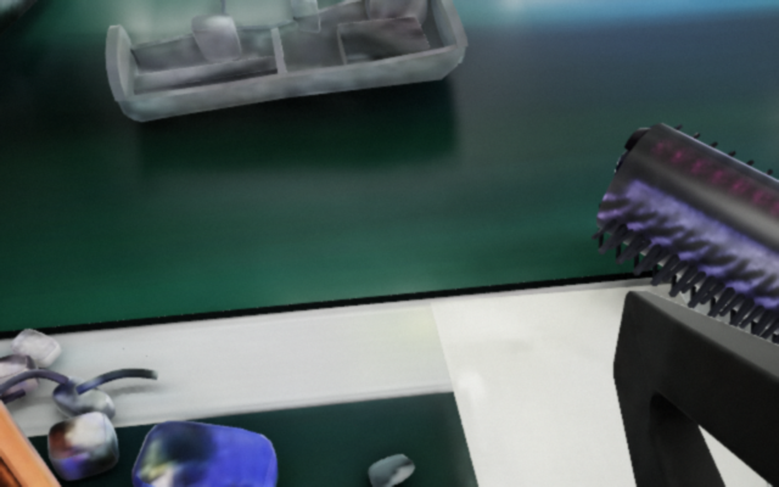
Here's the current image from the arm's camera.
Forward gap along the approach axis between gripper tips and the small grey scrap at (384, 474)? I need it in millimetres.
125
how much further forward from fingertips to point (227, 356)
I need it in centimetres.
19
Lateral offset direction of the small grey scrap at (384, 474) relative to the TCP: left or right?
right
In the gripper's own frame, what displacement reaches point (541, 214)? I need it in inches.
right by 4 / down by 6 / forward by 12
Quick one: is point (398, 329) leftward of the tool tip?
nope
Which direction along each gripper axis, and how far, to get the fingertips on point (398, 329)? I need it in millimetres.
right by 17 / down by 144 / forward by 200
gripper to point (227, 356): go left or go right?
left
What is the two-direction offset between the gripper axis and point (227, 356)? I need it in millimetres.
left by 60 / down by 148
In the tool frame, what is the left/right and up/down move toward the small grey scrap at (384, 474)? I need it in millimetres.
right by 11 / down by 157
